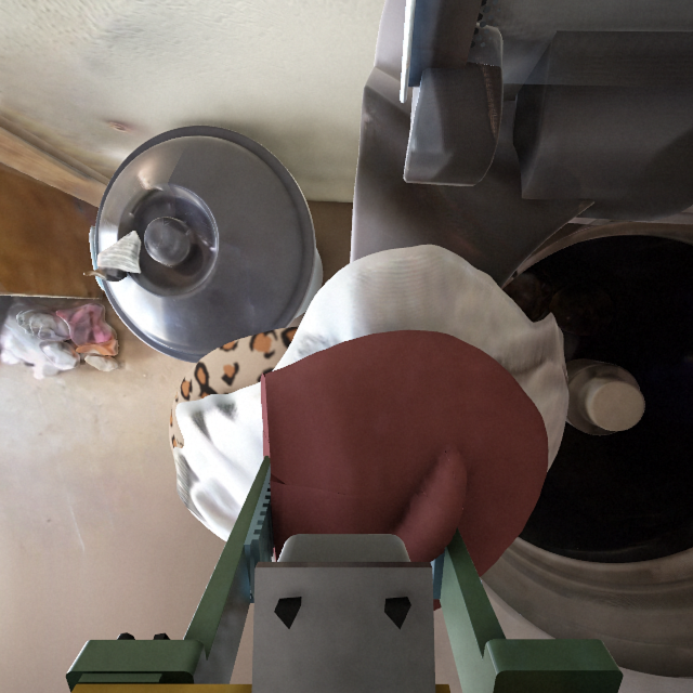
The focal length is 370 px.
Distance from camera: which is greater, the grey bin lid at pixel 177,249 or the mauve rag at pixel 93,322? The mauve rag
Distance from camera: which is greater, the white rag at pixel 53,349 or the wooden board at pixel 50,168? The white rag
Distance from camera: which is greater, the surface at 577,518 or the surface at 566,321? The surface at 566,321
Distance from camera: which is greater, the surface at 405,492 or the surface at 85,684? The surface at 405,492
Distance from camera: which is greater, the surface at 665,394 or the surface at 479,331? The surface at 665,394
